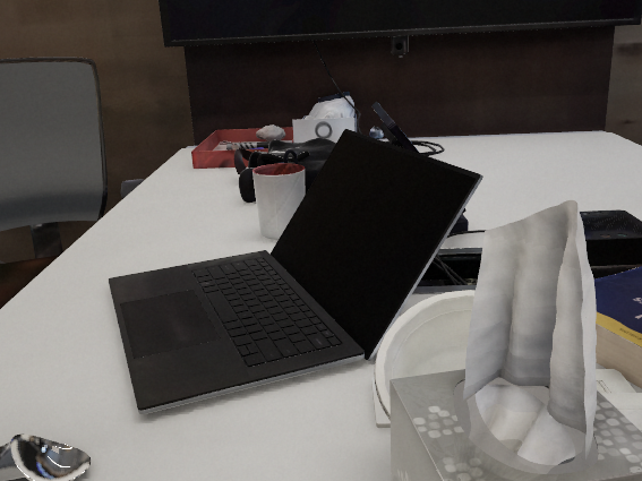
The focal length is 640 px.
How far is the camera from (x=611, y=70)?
6.671 ft

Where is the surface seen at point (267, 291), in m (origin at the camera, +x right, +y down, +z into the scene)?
(-0.067, 0.064, 0.813)

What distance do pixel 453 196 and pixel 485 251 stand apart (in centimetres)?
34.3

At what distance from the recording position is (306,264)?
0.86 m

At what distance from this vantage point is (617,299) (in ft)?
2.21

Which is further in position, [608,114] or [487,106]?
[608,114]

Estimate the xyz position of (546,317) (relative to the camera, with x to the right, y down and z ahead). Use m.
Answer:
(0.117, 0.040, 0.333)

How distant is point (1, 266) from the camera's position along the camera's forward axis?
1747 mm

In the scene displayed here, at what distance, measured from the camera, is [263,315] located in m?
0.75

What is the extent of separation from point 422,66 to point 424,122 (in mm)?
156

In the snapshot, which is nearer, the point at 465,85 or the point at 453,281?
the point at 453,281

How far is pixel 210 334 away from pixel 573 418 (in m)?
0.46

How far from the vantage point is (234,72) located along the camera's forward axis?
179.7cm

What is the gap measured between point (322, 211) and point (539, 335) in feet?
1.86

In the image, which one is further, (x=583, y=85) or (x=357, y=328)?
(x=583, y=85)

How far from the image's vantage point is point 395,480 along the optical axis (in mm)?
396

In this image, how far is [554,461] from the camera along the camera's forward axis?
33.8 centimetres
